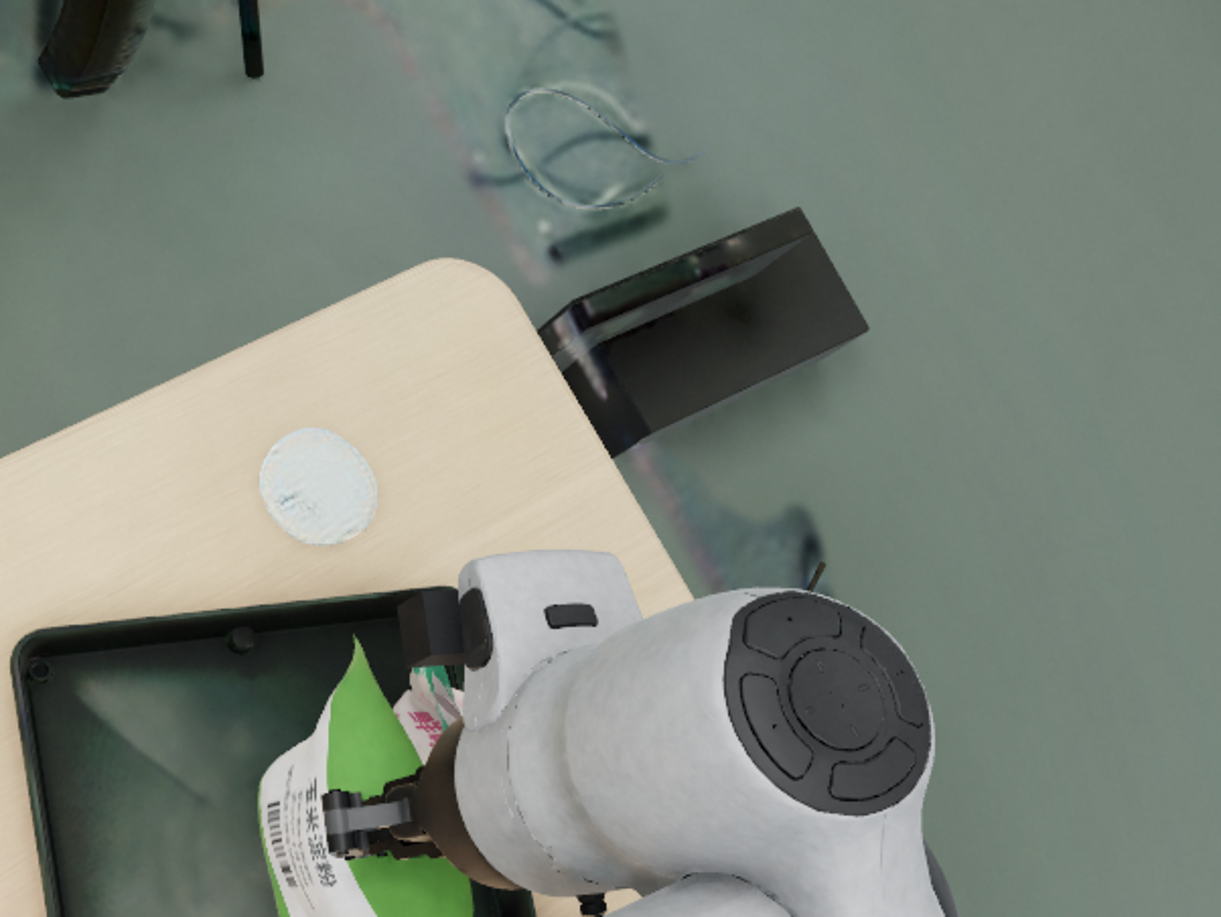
Q: To grasp the round disc, what opening width is needed?
A: around 0.08 meters
Q: Camera-to-round disc range?
A: around 1.06 meters
Q: Can you tell how far the dark brown furniture @ (96, 19) is from the camera?
A: around 1.71 meters
